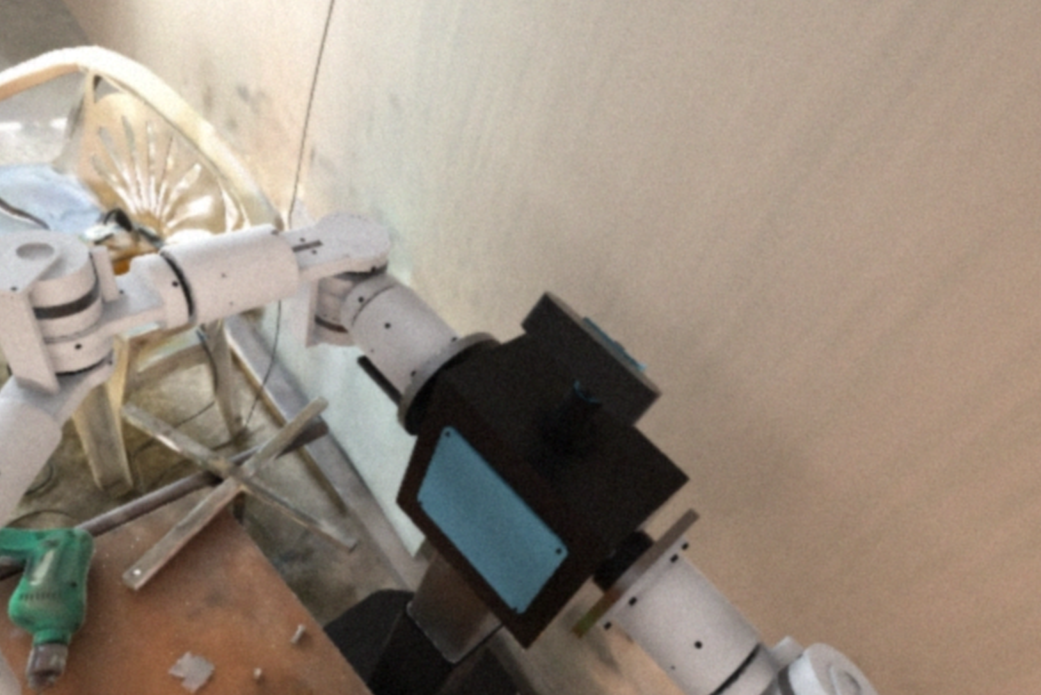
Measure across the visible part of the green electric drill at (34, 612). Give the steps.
True size ≈ 24.5 cm
Edge pixels: (34, 529), (34, 691)
Size in pixels = 691 - 529 = 162 px
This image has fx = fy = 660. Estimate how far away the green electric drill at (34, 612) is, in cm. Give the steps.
Distance from the camera = focal length × true size / size in pixels = 660 × 24.5 / 162 = 99.8 cm
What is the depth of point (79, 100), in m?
1.94
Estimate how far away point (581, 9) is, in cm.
112.9
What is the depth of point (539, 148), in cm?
129.5
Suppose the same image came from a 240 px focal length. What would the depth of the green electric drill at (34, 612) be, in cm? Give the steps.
Distance from the camera = focal length × true size / size in pixels = 240 × 24.5 / 162 = 36.3 cm
